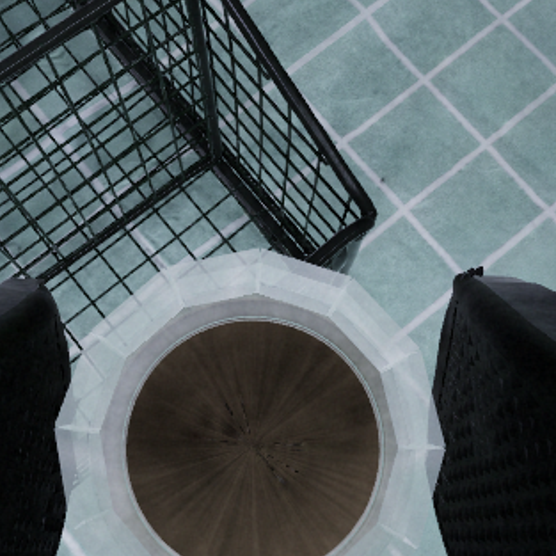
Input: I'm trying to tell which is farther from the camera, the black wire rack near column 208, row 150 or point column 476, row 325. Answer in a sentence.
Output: In this photo, of the black wire rack near column 208, row 150 and point column 476, row 325, the more distant one is the black wire rack near column 208, row 150.
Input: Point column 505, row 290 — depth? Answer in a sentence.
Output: From the viewpoint of this photo, point column 505, row 290 is 6.4 cm away.
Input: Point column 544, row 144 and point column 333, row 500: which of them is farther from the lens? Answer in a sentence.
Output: Between point column 544, row 144 and point column 333, row 500, the greater distance from the camera belongs to point column 544, row 144.
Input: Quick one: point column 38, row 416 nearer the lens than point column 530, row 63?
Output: yes
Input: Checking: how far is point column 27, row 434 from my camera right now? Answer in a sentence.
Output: The distance between the lens and point column 27, row 434 is 6.3 cm.
